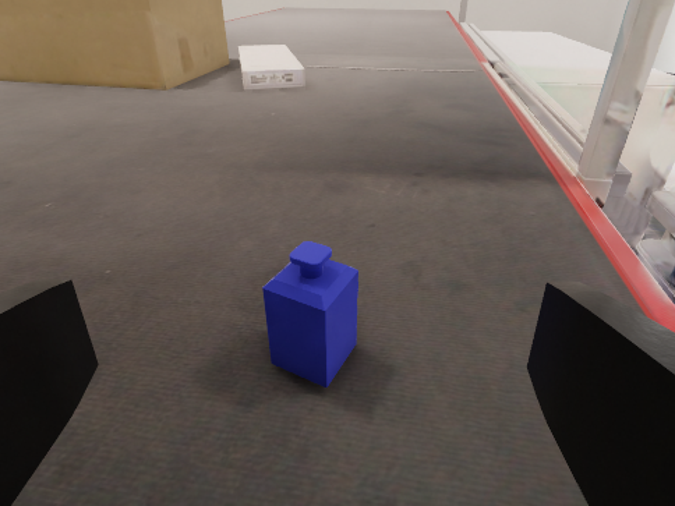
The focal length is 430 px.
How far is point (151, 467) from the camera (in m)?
0.239
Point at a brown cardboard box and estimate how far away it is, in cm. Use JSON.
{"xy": [145, 11], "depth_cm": 93.3}
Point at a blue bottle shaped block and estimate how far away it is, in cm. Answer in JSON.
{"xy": [301, 301], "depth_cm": 25.6}
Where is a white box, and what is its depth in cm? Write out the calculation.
Location: (287, 71)
Opposite edges: (241, 68), (301, 65)
Span in pixels = √((301 - 241)² + (68 - 65)²) = 60 px
Physical span ≈ 14.5 cm
Distance from the camera = focal length · physical span / span in pixels = 430 · 14.5 / 60 = 103.9 cm
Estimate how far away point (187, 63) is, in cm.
109.1
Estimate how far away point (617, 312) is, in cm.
6.3
